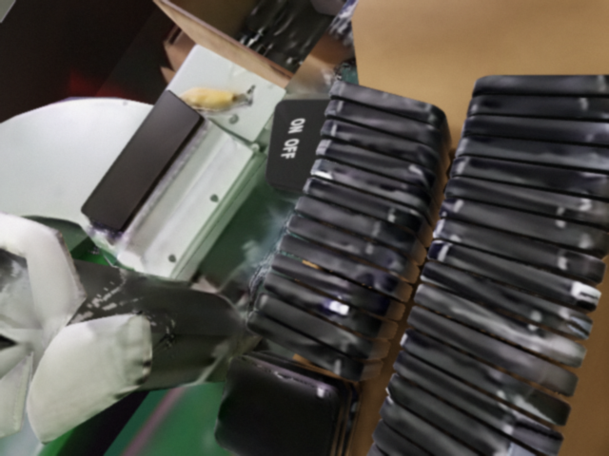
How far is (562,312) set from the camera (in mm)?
207

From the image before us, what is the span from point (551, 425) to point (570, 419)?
0.04 meters

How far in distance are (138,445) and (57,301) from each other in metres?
0.27

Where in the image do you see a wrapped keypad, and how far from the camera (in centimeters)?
[487,344], 21.8 centimeters

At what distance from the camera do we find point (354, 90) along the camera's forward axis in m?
0.29

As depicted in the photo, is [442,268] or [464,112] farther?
[464,112]

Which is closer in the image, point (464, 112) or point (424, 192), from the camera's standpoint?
point (424, 192)

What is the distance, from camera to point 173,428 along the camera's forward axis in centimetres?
37.4

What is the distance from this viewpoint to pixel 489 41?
325 mm

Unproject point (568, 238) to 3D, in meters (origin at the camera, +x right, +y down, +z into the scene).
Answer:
(0.137, 0.006, 0.214)

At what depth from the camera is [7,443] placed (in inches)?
18.59

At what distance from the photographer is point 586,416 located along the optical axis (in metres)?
0.24

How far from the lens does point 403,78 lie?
0.35 m

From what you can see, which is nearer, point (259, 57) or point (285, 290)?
point (285, 290)

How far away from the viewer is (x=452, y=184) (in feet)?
0.81

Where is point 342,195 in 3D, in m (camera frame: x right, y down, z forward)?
(0.025, -0.022, 0.275)

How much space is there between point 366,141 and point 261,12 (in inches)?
27.29

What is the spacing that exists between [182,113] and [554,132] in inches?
12.56
